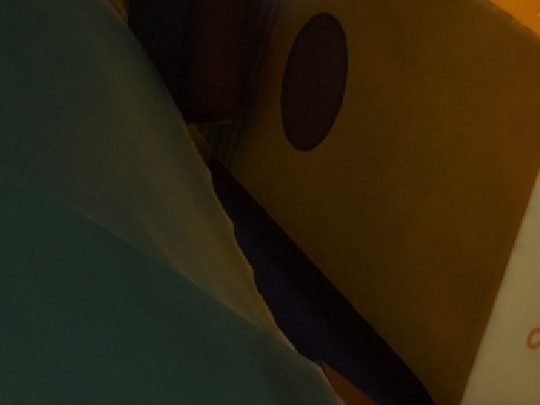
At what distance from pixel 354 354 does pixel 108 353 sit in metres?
0.08

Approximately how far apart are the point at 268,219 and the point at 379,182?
0.03 m

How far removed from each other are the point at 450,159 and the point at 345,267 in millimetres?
23

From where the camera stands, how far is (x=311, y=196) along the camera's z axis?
1.027 ft

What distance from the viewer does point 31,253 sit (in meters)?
0.22

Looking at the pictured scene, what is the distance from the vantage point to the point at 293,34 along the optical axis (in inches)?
12.72

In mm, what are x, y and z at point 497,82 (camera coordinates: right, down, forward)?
(23, -12, 280)

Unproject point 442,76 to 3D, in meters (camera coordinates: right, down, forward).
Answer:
(0.018, -0.013, 0.290)

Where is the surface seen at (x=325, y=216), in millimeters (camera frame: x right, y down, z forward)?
(6, 2, 309)

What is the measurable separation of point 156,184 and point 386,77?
3.4 centimetres

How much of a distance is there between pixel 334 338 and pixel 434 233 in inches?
0.74

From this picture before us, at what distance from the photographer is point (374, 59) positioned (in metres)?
0.30

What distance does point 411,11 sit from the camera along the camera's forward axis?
29.8 cm

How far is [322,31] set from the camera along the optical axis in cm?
31.7

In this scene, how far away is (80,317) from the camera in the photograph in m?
0.21

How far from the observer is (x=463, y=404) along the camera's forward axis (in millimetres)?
278

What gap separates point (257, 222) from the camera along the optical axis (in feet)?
1.05
